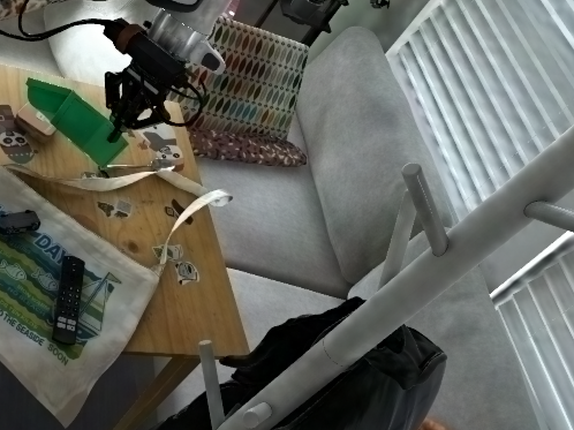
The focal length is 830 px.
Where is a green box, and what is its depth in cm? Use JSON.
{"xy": [72, 121], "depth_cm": 128.1}
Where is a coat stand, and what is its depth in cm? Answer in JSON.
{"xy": [542, 193], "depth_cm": 68.3}
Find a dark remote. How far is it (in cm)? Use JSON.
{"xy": [63, 303], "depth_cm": 125.0}
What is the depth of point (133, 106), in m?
1.287
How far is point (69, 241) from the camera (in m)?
1.353
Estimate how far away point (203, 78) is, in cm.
250.2
